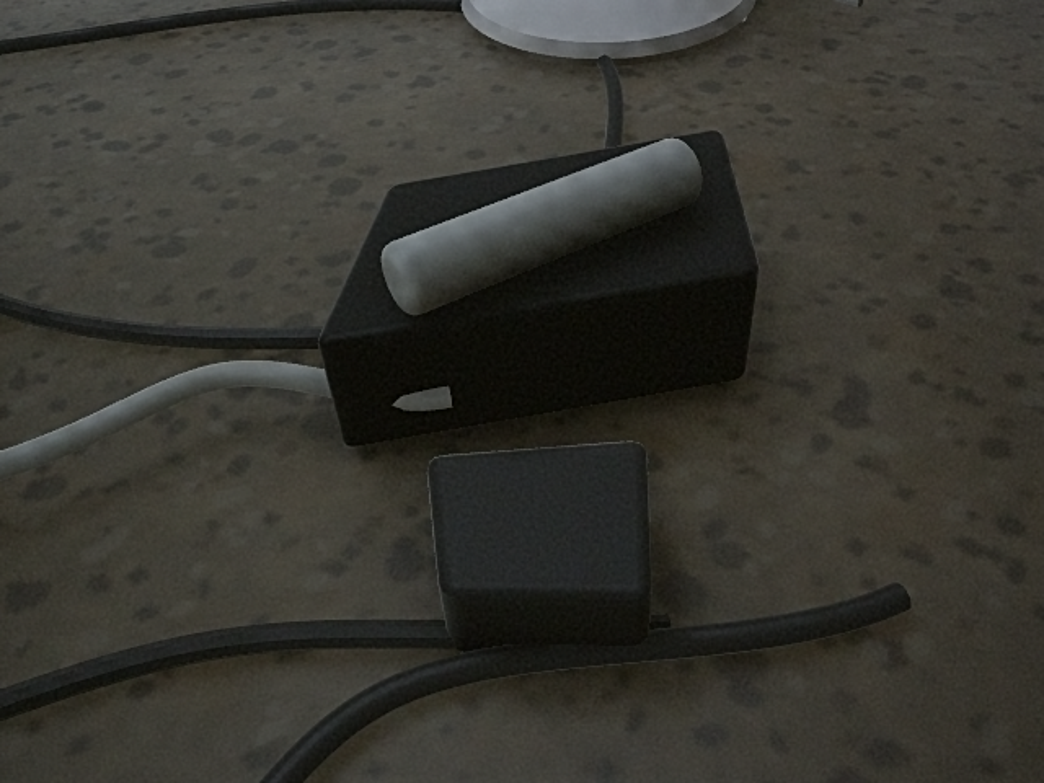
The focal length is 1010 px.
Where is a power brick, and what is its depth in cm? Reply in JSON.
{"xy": [547, 256], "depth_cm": 23.0}
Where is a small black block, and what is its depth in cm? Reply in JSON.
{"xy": [565, 542], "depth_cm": 19.4}
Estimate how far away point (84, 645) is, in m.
0.210
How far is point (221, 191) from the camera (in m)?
0.334
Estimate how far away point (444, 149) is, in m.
0.346
